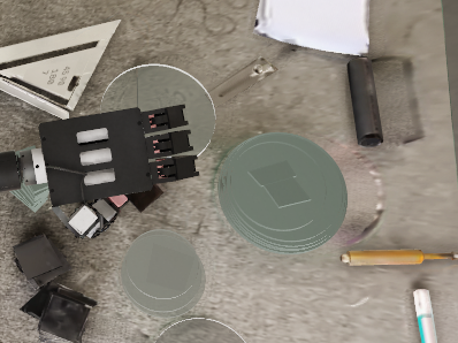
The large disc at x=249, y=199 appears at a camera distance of 1.3m.
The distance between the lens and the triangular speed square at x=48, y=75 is 1.4m.
